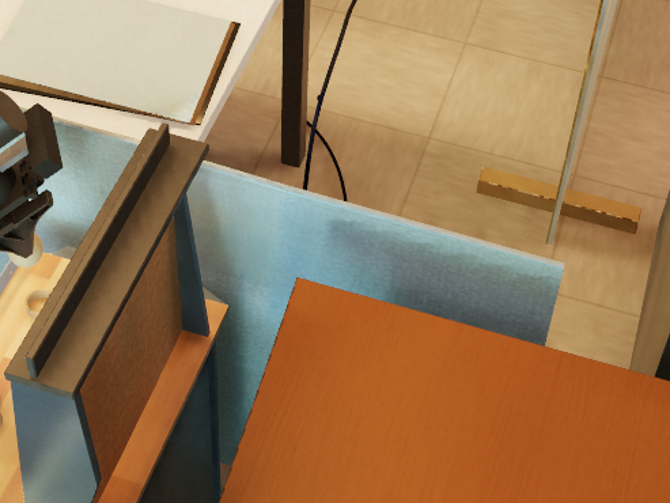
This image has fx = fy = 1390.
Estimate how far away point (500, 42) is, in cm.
308.1
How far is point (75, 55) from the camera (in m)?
1.939
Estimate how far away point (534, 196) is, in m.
2.719
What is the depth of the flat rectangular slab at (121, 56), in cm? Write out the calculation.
True size ~ 31.1 cm
Endpoints: (8, 29), (218, 80)
Size in pixels = sqrt((218 - 8)**2 + (80 - 29)**2) = 216 px
Depth = focal length * true size / size in pixels = 1390 * 31.1 / 216 = 200.1 cm
